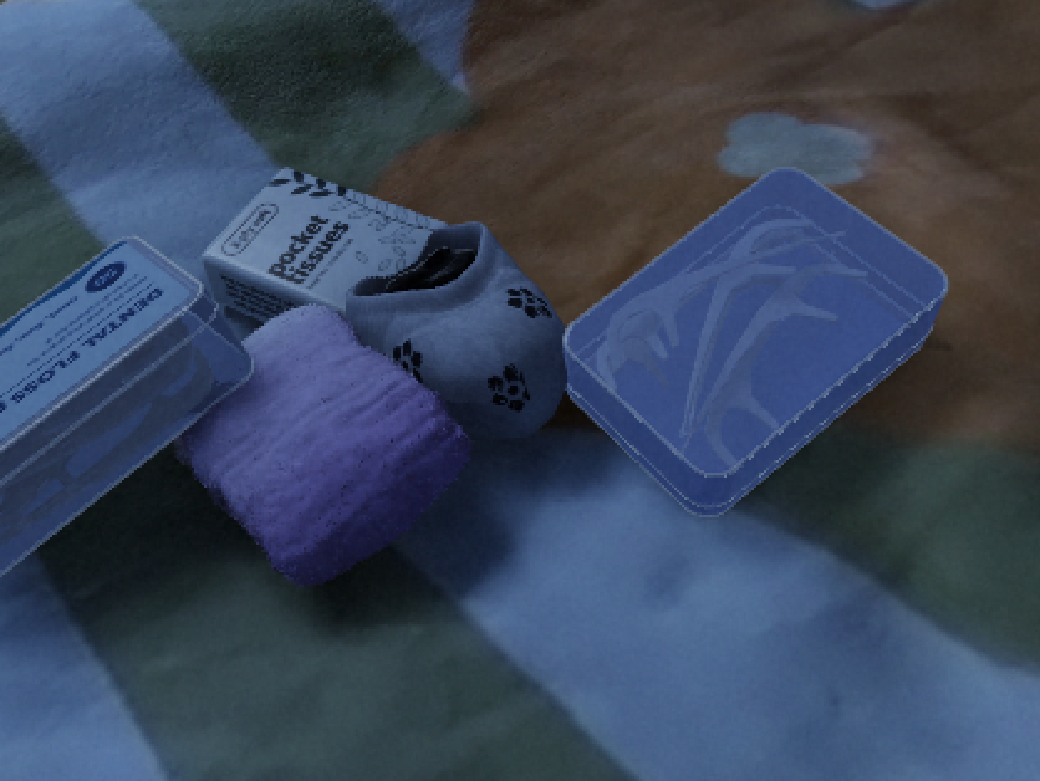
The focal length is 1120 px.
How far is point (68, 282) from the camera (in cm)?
30.4
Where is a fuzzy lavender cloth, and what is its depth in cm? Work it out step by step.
Pixel: (317, 426)
Opposite edges: (243, 527), (395, 360)
Size in pixels = √((395 − 243)² + (527 − 360)²) = 226 px
True size ≈ 5.3 cm
Distance from the camera = focal length × true size ÷ size in pixels = 1120 × 5.3 ÷ 226 = 26.3 cm
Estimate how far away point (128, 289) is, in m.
0.286
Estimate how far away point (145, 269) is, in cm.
29.0
